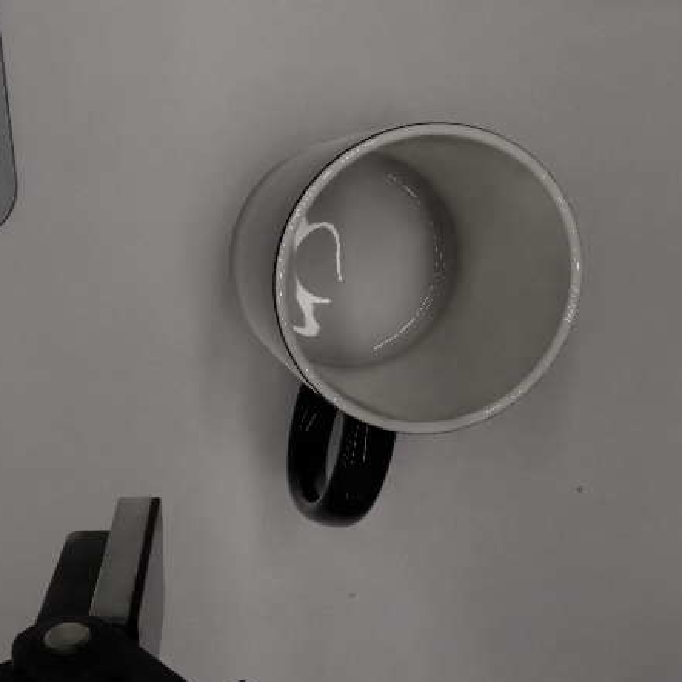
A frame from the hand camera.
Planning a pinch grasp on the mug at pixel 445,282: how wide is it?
8.5 cm, roughly.
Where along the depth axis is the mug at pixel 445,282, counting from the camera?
It's 34.7 cm away.
